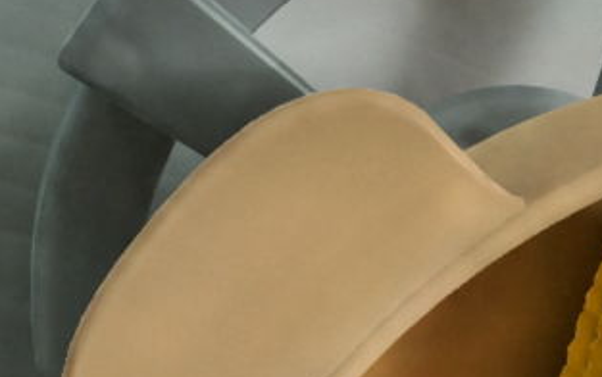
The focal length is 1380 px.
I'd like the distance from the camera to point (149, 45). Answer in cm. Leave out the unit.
15.7
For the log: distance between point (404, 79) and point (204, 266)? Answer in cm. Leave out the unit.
8.7
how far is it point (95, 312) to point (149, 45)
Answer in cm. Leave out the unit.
5.7
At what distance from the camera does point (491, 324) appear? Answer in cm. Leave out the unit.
16.0
